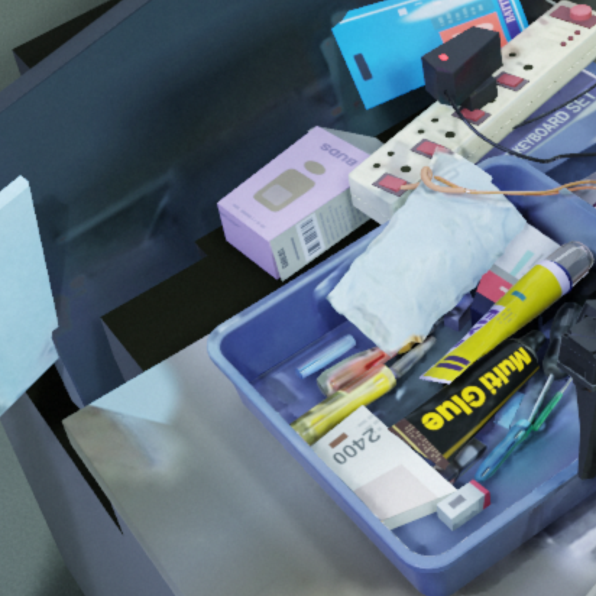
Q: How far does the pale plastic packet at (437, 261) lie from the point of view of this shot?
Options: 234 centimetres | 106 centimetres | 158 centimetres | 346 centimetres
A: 106 centimetres
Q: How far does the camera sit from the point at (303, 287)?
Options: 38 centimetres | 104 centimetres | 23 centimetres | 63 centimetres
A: 104 centimetres
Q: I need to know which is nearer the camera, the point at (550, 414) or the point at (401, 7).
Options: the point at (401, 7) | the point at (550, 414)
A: the point at (550, 414)
